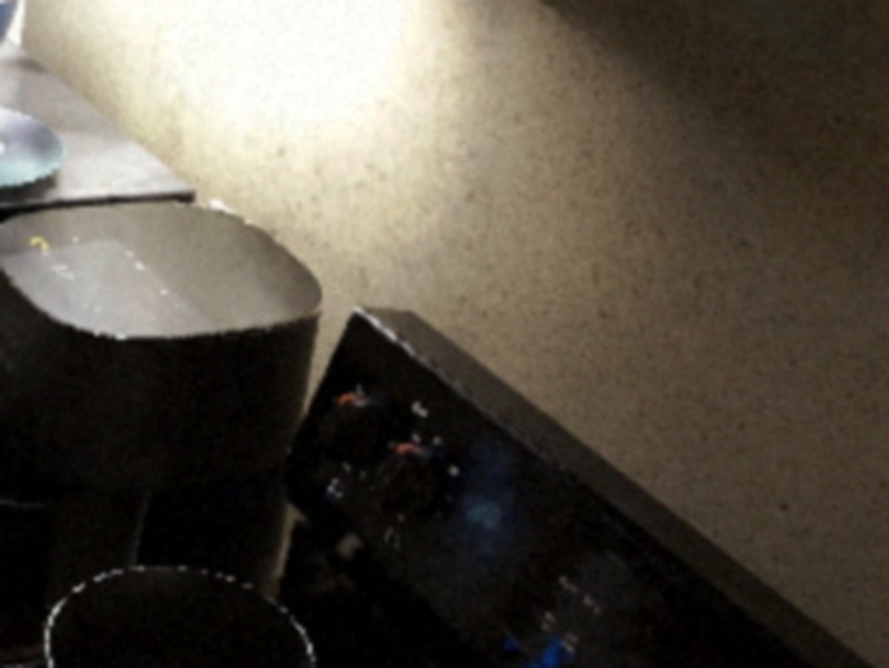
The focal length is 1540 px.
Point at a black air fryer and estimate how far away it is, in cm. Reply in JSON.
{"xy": [78, 358], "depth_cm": 119.5}
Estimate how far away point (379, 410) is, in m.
1.147
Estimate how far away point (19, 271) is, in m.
1.255
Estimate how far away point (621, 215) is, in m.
1.089
